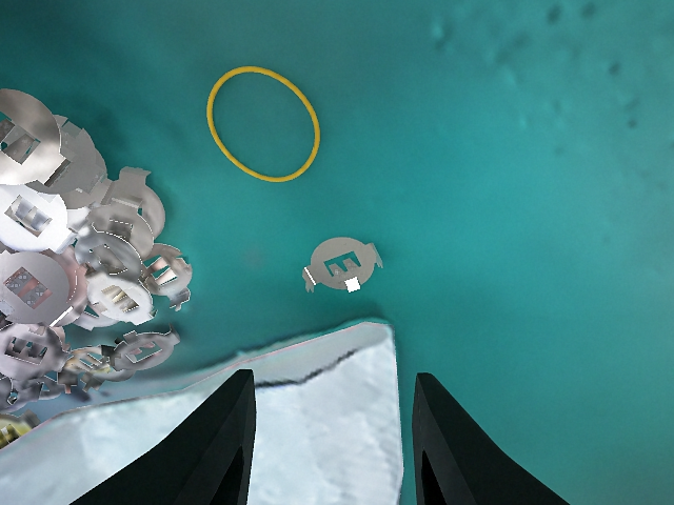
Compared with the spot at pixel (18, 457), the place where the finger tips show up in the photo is higher.
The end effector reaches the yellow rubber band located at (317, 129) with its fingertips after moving 0.005 m to the left, 0.042 m up and 0.045 m forward.
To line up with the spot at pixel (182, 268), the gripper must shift left.
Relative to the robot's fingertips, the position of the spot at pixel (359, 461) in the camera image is lower.
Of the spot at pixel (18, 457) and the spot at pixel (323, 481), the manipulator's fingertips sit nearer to the spot at pixel (323, 481).
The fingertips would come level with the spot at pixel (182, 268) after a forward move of 0.050 m.
